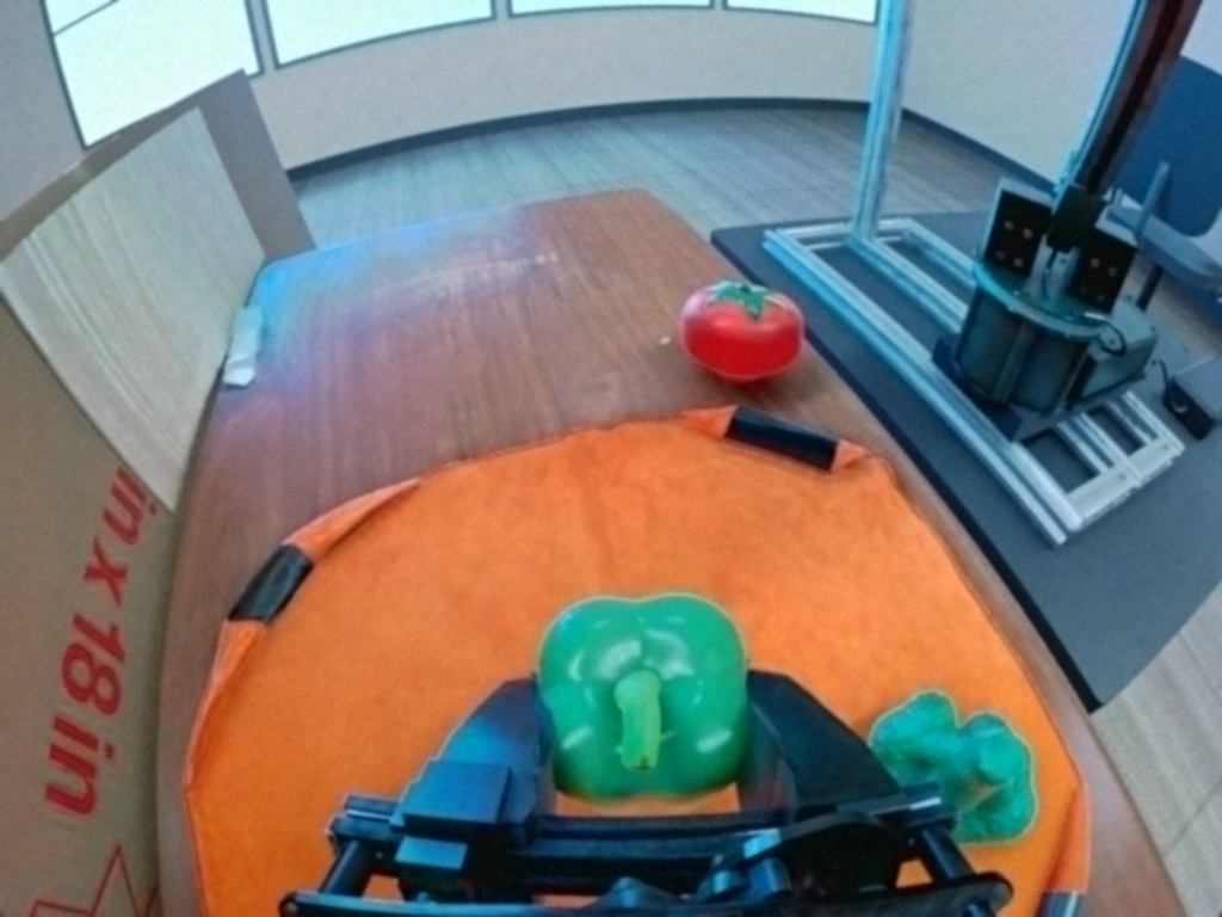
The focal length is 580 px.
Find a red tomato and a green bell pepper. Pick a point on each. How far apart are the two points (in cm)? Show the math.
Red tomato: pixel (751, 345), depth ≈ 24.6 cm
Green bell pepper: pixel (604, 676), depth ≈ 10.4 cm
Difference in the image plane ≈ 10.9 cm
Depth difference = 24.6 - 10.4 = 14.2 cm
Total distance = √(difference in the image plane² + depth difference²) = √(10.9² + 14.2²) = 17.9 cm
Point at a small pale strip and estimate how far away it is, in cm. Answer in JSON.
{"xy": [250, 320], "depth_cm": 35.0}
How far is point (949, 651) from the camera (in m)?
0.18
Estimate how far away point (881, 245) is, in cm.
49.9
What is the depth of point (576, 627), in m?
0.11
